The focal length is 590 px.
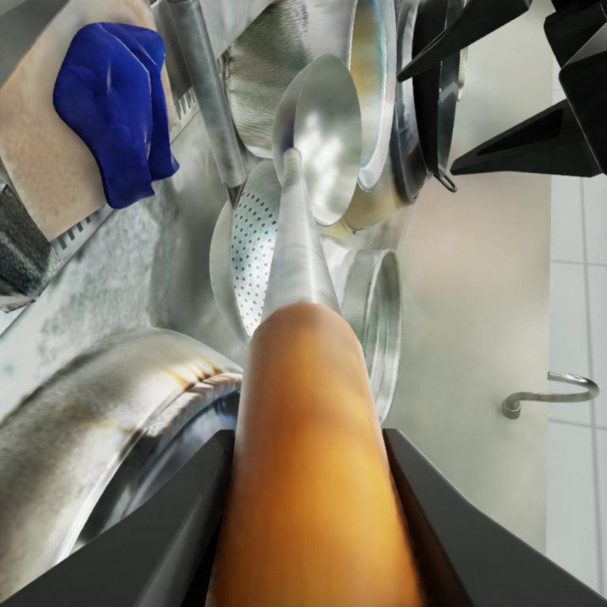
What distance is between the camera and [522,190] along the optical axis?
1913 millimetres

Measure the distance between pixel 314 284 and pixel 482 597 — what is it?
10.1 cm

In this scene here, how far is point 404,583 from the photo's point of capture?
0.213 ft

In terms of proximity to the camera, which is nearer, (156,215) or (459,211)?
(156,215)

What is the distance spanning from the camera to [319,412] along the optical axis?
9.2cm

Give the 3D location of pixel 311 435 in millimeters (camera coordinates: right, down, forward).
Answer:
(1, 19, 86)

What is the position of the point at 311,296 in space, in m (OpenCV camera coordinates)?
(0.002, -0.002, 0.143)

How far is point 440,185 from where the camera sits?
190.7cm

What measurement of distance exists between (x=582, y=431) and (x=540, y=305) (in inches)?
13.36

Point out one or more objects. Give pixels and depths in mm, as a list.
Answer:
- ladle (313,538): 66 mm
- blue cloth (133,129): 408 mm

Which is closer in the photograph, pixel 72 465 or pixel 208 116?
pixel 72 465

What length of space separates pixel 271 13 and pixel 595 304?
1.35 meters

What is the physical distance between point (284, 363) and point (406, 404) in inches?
49.19

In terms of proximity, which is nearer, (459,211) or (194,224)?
(194,224)

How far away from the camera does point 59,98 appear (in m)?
0.37

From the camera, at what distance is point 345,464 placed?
81 millimetres

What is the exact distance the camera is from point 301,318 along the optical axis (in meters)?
0.12

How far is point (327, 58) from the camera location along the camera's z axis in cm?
45.1
